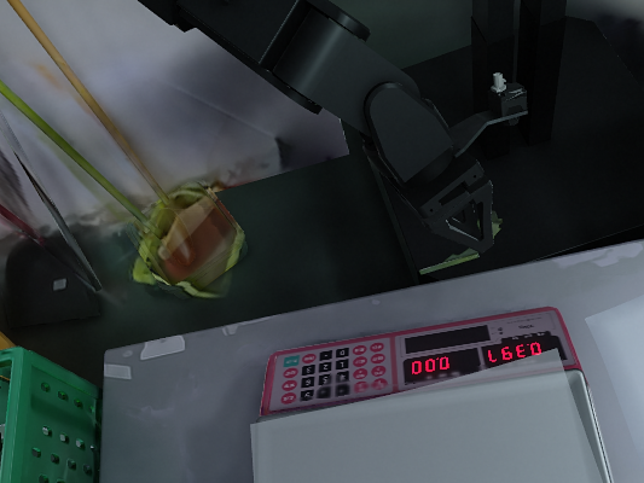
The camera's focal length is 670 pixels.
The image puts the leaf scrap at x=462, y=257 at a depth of 64 centimetres.
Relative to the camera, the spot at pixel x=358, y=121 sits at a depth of 53 centimetres.
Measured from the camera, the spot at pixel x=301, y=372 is 66 centimetres away.
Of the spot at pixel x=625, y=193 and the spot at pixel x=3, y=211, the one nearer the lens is the spot at pixel x=625, y=193.
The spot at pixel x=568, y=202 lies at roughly 138 centimetres from the camera.
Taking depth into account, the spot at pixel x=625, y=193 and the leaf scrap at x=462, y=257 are 88 centimetres apart.
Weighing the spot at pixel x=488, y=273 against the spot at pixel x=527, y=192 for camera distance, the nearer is the spot at pixel x=488, y=273.
